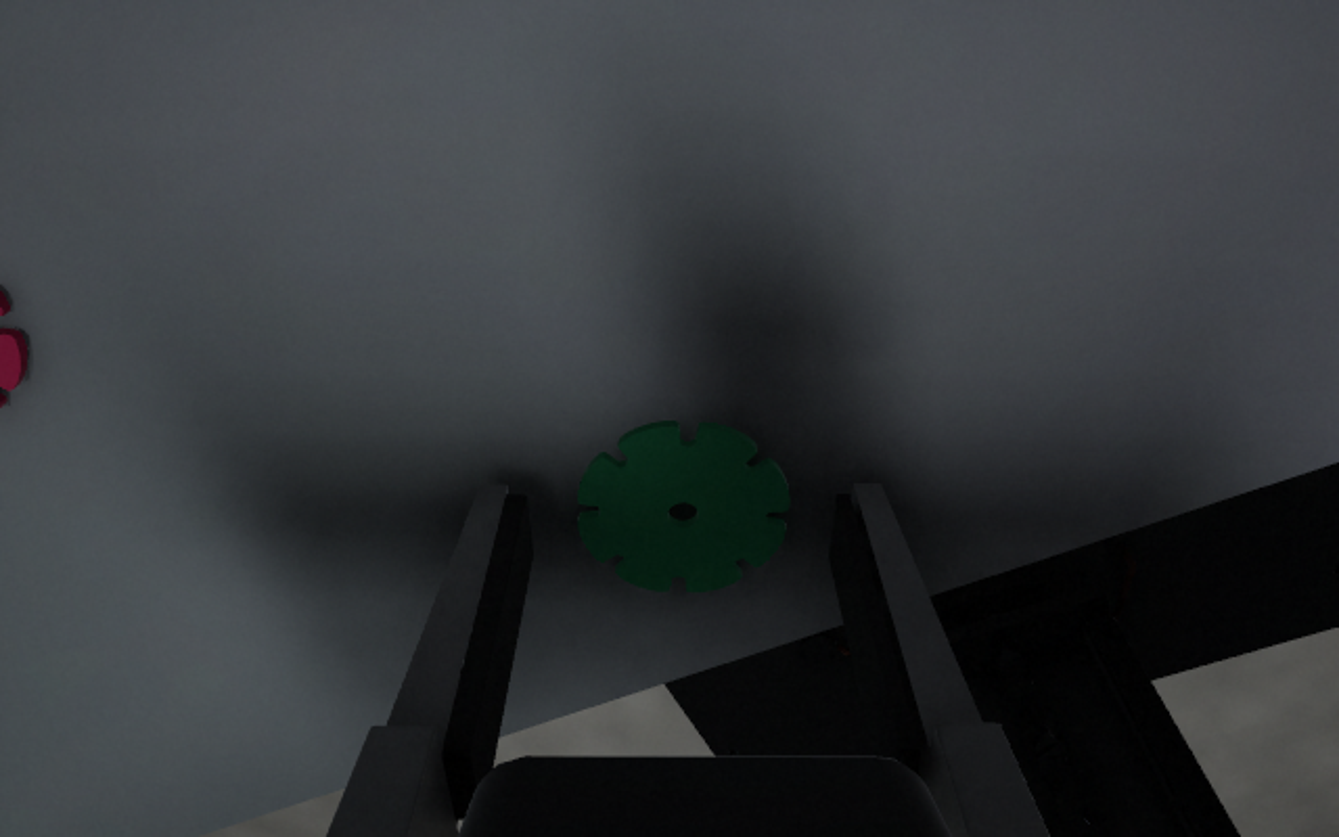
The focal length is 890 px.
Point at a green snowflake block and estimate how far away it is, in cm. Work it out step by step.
Pixel: (724, 450)
Opposite edges: (598, 506), (788, 506)
Size in the image = 788 − 598 = 190 px
Physical size ≈ 3.0 cm
Distance = focal length × physical size ÷ size in the image = 890 × 3.0 ÷ 190 = 14.1 cm
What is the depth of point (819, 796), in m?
0.04
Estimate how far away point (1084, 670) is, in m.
0.58
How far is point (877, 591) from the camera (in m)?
0.12
